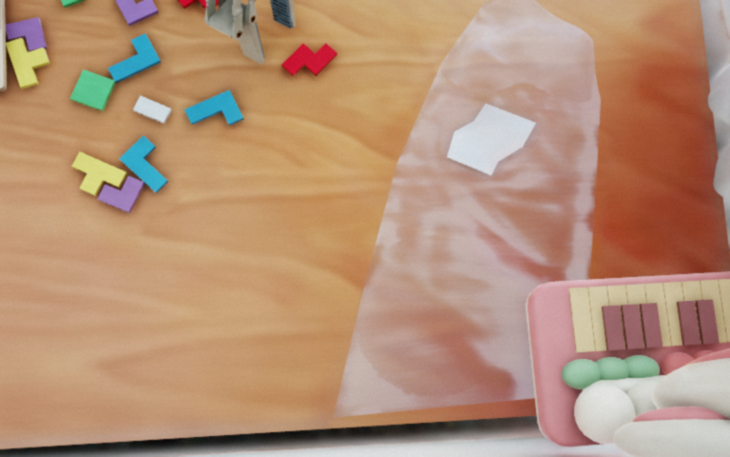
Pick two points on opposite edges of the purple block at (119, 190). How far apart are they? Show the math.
Physical size ≈ 3.1 cm
Endpoints: (104, 184), (136, 197)
Size in the image = sqrt((136 - 104)^2 + (197 - 184)^2) = 35 px
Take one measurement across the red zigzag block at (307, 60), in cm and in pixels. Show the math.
Physical size ≈ 4.5 cm
Endpoints: (292, 76), (325, 42)
Size in the image = sqrt((325 - 292)^2 + (76 - 42)^2) = 47 px
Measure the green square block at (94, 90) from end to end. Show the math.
Physical size ≈ 3.1 cm
Endpoints: (77, 83), (109, 97)
Size in the image = sqrt((109 - 77)^2 + (97 - 83)^2) = 35 px
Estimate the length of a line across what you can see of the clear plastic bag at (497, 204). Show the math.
Physical size ≈ 38.6 cm
Endpoints: (444, 407), (548, 11)
Size in the image = sqrt((548 - 444)^2 + (407 - 11)^2) = 409 px
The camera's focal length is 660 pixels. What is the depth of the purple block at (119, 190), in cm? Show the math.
Distance from the camera = focal length * physical size / size in the image = 660 * 3.1 / 35 = 58.5 cm
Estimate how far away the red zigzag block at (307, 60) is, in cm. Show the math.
Distance from the camera = focal length * physical size / size in the image = 660 * 4.5 / 47 = 63.2 cm
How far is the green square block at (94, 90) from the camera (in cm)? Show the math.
Distance from the camera = focal length * physical size / size in the image = 660 * 3.1 / 35 = 58.5 cm
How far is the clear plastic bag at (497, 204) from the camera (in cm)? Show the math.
Distance from the camera = focal length * physical size / size in the image = 660 * 38.6 / 409 = 62.3 cm
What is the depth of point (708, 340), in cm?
50.3
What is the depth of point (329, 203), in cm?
60.2
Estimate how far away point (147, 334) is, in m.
0.568
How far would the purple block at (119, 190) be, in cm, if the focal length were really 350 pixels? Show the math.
Distance from the camera = focal length * physical size / size in the image = 350 * 3.1 / 35 = 31.0 cm
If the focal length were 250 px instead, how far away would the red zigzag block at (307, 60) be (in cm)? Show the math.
Distance from the camera = focal length * physical size / size in the image = 250 * 4.5 / 47 = 23.9 cm
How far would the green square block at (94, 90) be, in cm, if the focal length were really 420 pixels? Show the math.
Distance from the camera = focal length * physical size / size in the image = 420 * 3.1 / 35 = 37.2 cm
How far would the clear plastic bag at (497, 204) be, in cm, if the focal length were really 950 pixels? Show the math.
Distance from the camera = focal length * physical size / size in the image = 950 * 38.6 / 409 = 89.7 cm
